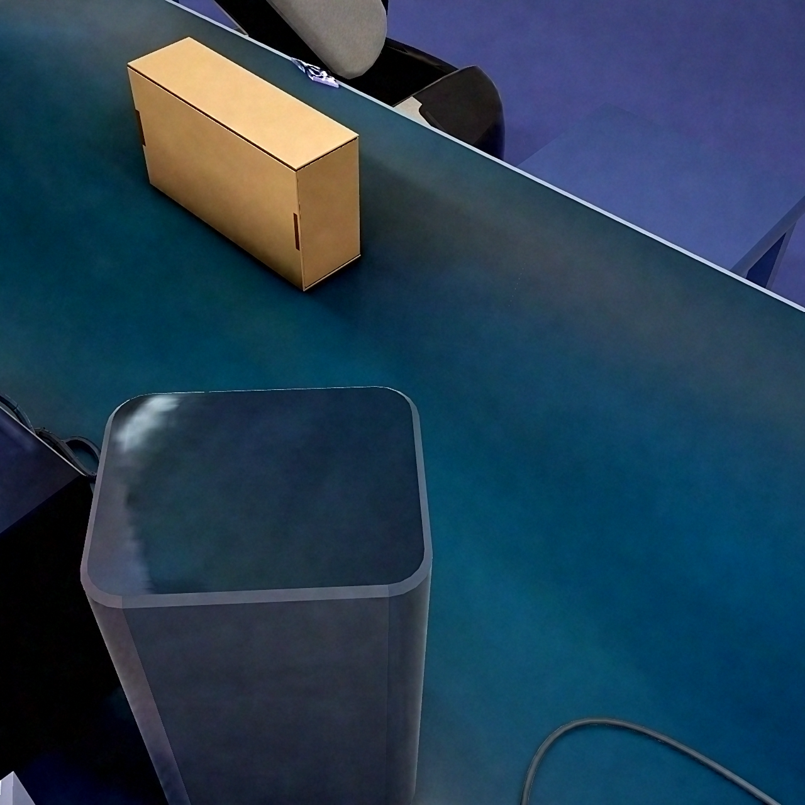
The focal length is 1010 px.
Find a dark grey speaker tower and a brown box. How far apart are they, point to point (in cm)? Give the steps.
Dark grey speaker tower: pixel (306, 634), depth: about 35.9 cm
Brown box: pixel (305, 233), depth: about 72.4 cm
Gap across the image: about 20.6 cm
Depth gap = 72.4 - 35.9 = 36.5 cm
Straight-line distance = sqrt(gap across the image^2 + depth gap^2) = sqrt(20.6^2 + 36.5^2) = 41.9 cm
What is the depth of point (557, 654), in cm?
56.1
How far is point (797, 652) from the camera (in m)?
0.565
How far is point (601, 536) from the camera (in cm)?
61.6
